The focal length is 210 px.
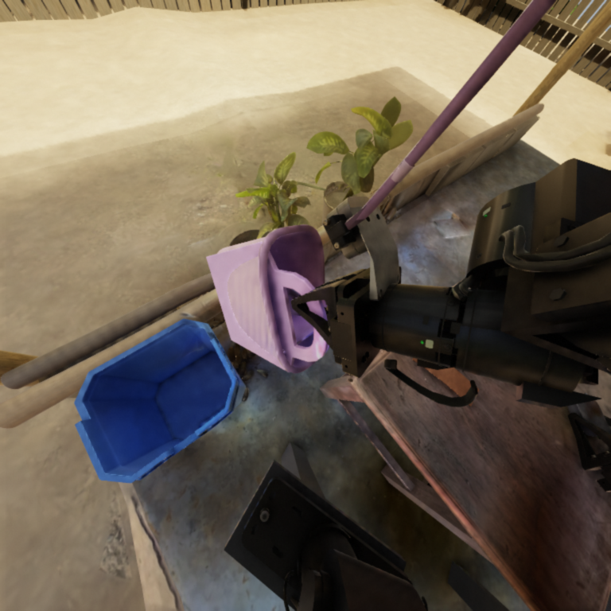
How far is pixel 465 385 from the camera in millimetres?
373

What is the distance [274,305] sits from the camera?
0.879ft

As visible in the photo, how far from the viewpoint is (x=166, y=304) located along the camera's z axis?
0.632m

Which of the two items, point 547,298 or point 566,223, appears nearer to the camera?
point 547,298

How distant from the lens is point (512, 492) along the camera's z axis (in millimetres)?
320

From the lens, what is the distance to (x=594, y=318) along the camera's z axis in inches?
2.53

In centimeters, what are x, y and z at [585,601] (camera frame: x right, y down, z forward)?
(37.7, 39.8, 28.0)

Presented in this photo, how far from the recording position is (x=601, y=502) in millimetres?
330

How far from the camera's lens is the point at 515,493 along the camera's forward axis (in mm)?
320

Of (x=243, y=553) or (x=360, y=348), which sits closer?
(x=360, y=348)

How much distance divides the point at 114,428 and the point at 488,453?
796 mm

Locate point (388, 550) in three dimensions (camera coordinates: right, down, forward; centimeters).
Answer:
(10.9, 32.0, 27.2)

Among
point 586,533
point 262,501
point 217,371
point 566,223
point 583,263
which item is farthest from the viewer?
point 217,371

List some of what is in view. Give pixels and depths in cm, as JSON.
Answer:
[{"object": "blue plastic bin", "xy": [149, 415], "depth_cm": 65.6}]

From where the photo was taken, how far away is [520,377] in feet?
0.373

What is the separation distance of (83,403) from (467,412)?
801 mm

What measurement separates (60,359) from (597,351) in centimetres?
90.7

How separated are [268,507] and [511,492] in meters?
0.371
